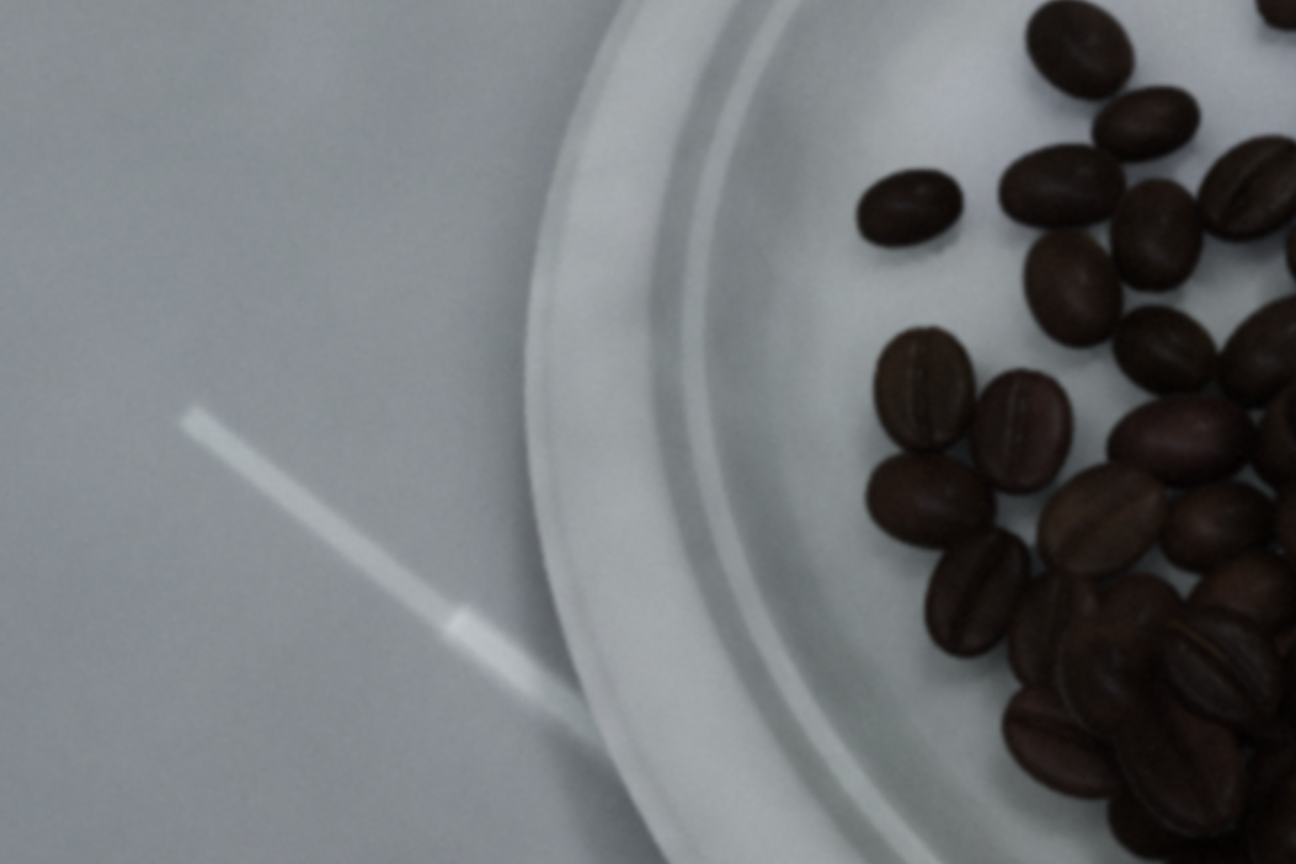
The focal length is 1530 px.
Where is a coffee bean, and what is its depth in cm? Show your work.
Location: (1048, 200)
Edges: (999, 187), (1126, 187)
Apparent size = 1126 − 999 = 127 px
Real size ≈ 1.1 cm
Distance = focal length × real size ÷ apparent size = 1530 × 1.1 ÷ 127 = 13.3 cm
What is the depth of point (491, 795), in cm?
12.3
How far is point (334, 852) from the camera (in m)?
0.123
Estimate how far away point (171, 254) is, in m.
0.151
